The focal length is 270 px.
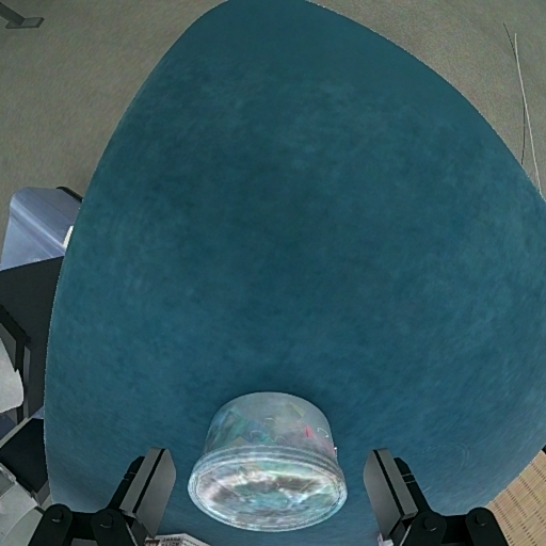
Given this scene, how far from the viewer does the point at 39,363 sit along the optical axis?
0.213 metres

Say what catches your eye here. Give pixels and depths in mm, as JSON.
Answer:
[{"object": "clear jar", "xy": [273, 426], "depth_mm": 142}]

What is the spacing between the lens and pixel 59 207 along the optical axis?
0.561 meters

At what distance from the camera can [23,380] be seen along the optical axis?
19.7 centimetres

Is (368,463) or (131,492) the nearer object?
(131,492)

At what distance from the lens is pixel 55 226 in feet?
1.669

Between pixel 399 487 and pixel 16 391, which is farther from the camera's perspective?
pixel 16 391

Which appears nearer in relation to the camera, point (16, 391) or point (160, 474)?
point (160, 474)

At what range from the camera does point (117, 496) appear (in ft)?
0.199

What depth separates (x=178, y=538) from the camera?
23.2 centimetres

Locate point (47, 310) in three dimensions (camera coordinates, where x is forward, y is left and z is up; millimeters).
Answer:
(250, 285, -48)

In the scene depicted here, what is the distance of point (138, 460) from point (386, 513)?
0.325 ft

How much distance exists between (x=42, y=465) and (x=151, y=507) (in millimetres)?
690

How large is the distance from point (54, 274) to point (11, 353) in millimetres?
173

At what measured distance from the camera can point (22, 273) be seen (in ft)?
0.851

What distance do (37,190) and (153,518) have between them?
0.897m

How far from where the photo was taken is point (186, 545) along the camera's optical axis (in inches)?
8.67

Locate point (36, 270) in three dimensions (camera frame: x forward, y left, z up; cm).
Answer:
(28.7, 35.1, 0.4)
